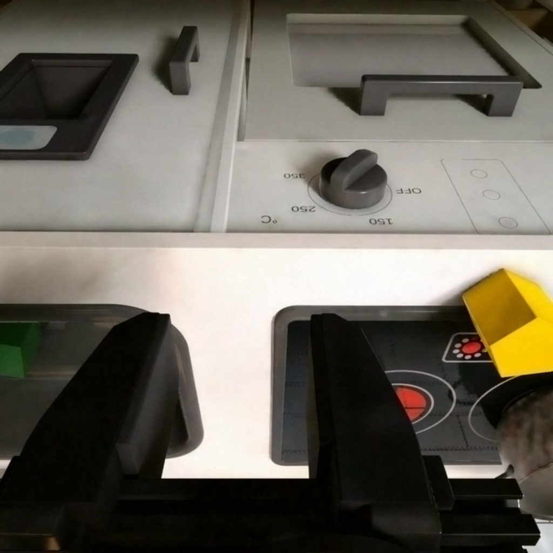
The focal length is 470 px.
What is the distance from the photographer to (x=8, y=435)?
1.250ft

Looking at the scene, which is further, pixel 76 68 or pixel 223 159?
pixel 76 68

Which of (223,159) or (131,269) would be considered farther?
(223,159)

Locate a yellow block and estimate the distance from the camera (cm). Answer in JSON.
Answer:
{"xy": [526, 344], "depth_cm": 22.3}

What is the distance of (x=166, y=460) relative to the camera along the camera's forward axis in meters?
0.392

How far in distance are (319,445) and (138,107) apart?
34.9 cm

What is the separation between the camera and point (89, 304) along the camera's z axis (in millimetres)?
260

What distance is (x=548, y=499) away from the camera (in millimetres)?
349

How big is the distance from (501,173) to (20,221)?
0.292m

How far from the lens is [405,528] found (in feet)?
0.218

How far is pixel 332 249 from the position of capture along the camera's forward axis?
235 mm

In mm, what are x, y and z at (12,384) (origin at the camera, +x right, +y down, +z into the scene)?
(-225, 92, 404)

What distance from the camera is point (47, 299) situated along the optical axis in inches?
10.13

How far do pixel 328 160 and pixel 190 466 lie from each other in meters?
0.275

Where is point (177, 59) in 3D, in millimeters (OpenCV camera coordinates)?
(-77, -169, 370)

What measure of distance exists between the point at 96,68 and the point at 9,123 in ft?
0.415

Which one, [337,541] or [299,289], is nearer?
[337,541]

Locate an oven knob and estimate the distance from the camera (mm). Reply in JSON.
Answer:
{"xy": [344, 188], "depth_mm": 266}

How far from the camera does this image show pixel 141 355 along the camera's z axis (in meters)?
0.094
